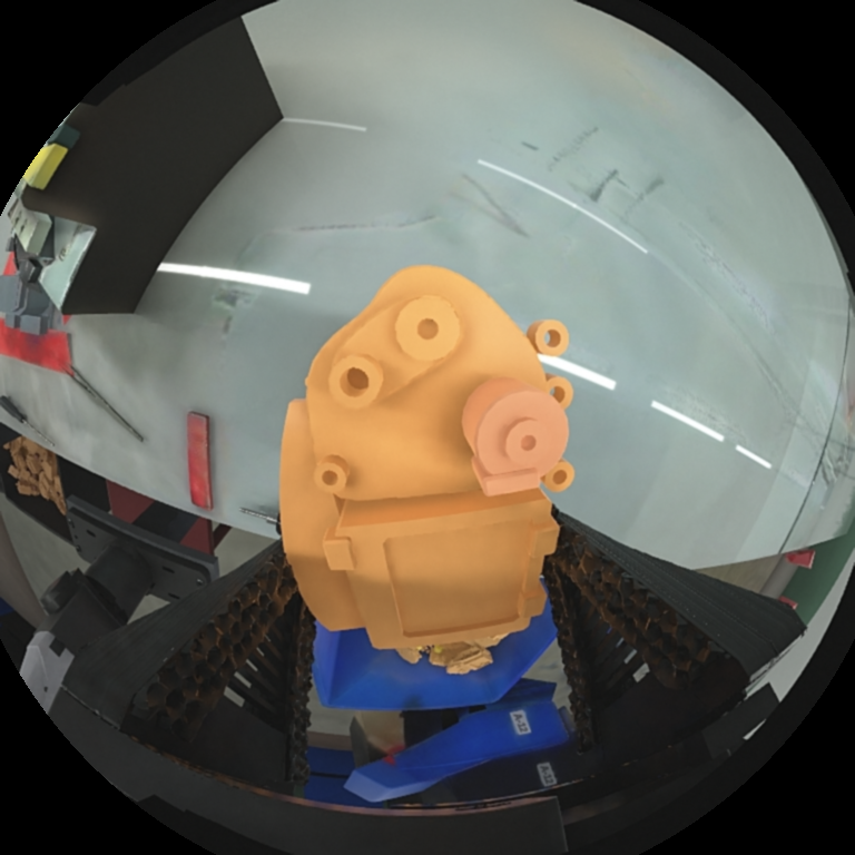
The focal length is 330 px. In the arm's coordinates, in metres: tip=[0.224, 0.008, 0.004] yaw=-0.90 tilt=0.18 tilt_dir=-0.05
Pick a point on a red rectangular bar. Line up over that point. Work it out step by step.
Red rectangular bar: at (200, 481)
Where the gripper would land: (416, 490)
Gap right in the image ~ -0.165 m
Gap up in the image ~ -0.035 m (as if seen from straight overhead; perspective puts the point's pixel above the landing spot)
Image right, in the arm's axes = (cos(yaw), sin(yaw)) = (cos(-0.90), sin(-0.90)) = (0.622, -0.783)
Image up, in the arm's axes = (-sin(yaw), cos(yaw)) = (0.783, 0.622)
Move = gap right * image right + gap up * image up = -0.165 * (0.622, -0.783) + (-0.035) * (0.783, 0.622) = (-0.130, 0.107) m
Goal = tip + move = (0.224, 0.008) + (-0.130, 0.107) = (0.094, 0.115) m
Length of the move = sqrt((-0.130)**2 + 0.107**2) = 0.168 m
Lined up already (within 0.02 m)? 0.168 >= 0.02, so no
